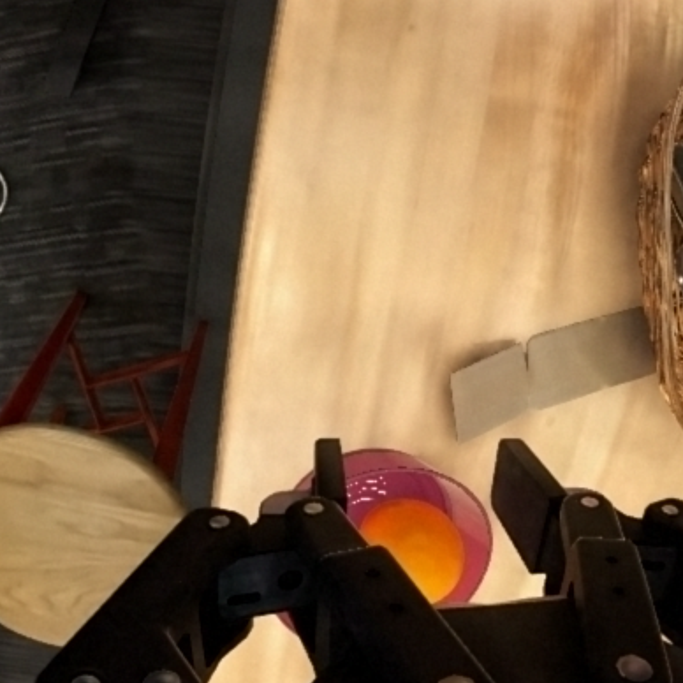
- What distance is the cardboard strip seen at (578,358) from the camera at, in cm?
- ~32.9 cm
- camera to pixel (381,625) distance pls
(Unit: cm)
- ~7.8 cm
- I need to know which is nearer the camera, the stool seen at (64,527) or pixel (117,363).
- the stool seen at (64,527)
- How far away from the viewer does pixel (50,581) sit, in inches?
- ~25.8 in
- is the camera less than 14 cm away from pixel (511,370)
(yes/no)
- no
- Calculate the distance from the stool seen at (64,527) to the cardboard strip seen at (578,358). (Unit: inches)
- ~23.1 in
